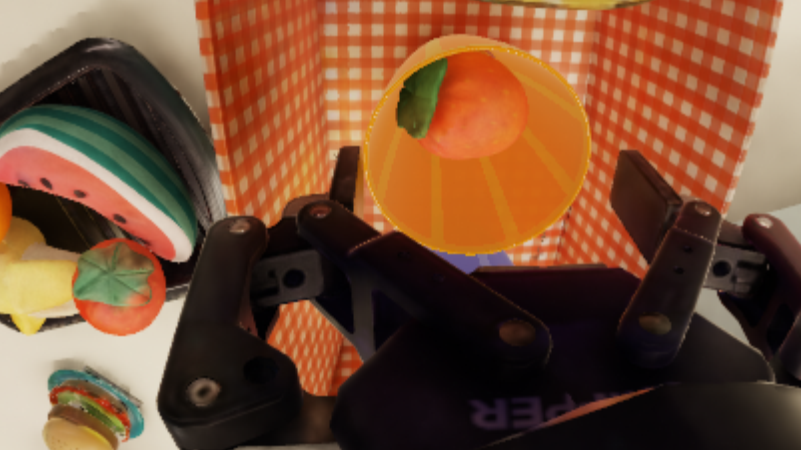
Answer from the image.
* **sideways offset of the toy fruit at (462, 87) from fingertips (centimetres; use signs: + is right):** -0.7
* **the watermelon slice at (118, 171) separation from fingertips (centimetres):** 17.1
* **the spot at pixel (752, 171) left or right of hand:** right
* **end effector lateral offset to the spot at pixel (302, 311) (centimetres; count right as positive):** -7.6
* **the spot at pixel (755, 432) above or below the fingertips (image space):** below
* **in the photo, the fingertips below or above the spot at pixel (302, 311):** above
